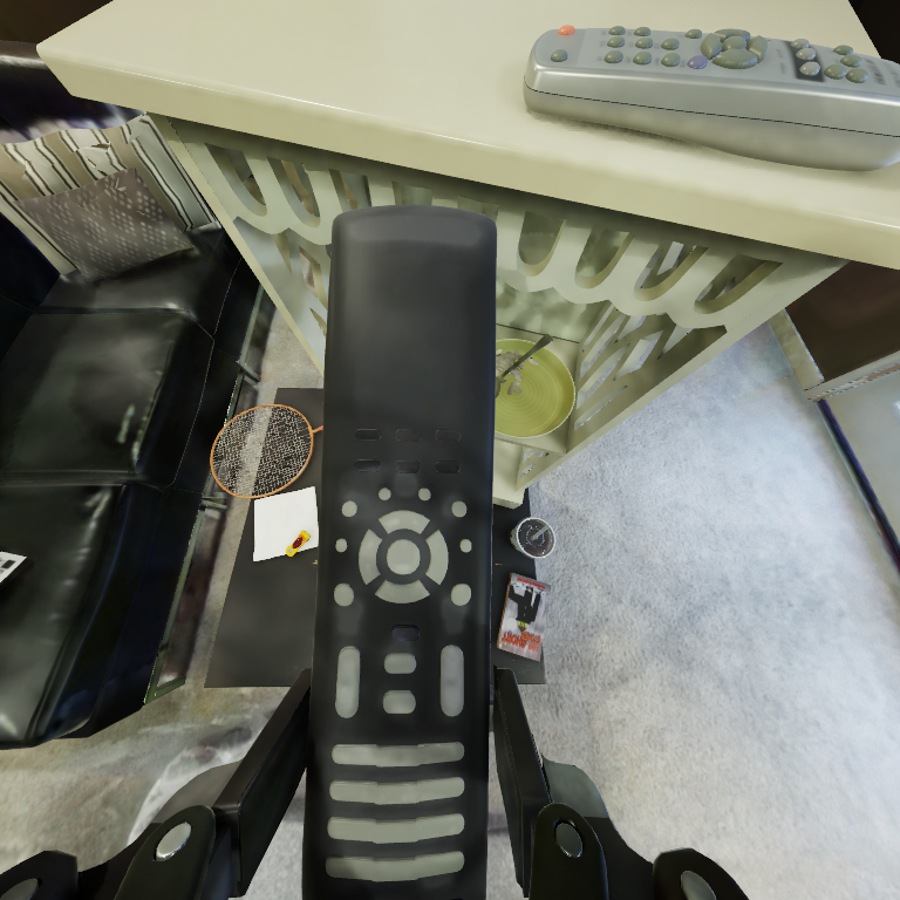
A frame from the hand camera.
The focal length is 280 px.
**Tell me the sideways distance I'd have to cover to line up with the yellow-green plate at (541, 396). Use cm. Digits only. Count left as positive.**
-16.9

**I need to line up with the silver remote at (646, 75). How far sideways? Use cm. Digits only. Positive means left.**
-9.1

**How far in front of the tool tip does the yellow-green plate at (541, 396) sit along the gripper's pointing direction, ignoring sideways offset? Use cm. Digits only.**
37.3

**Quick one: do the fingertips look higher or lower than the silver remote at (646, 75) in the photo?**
lower

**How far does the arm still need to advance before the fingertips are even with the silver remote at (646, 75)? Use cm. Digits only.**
1.4

